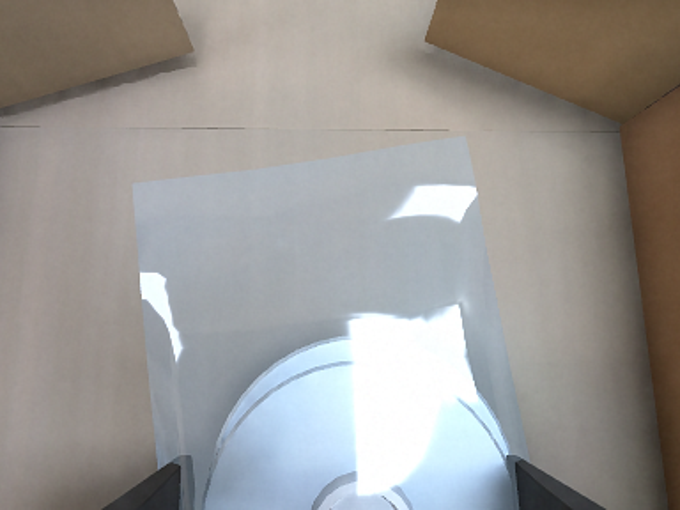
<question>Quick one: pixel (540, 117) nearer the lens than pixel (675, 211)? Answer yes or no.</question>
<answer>no</answer>
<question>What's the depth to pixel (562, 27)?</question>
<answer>0.119 m</answer>
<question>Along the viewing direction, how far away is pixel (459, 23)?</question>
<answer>0.131 m</answer>
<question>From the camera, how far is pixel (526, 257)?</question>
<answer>0.137 m</answer>
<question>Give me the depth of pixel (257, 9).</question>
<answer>0.150 m</answer>
